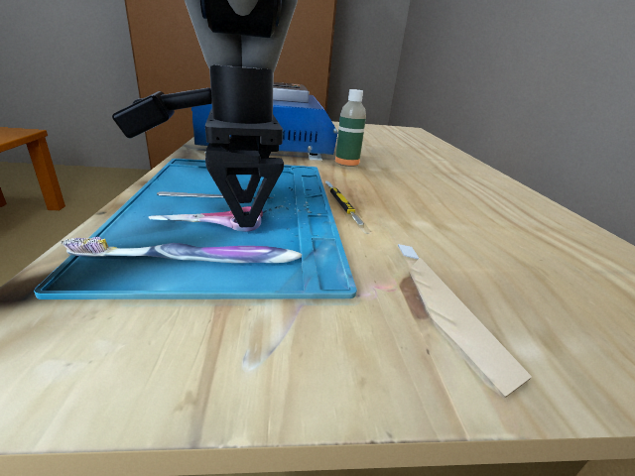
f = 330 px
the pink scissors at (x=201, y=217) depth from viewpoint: 0.365m
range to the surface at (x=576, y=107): 1.043m
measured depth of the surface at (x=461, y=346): 0.236m
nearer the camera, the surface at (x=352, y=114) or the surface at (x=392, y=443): The surface at (x=392, y=443)
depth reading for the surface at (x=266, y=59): 0.287m
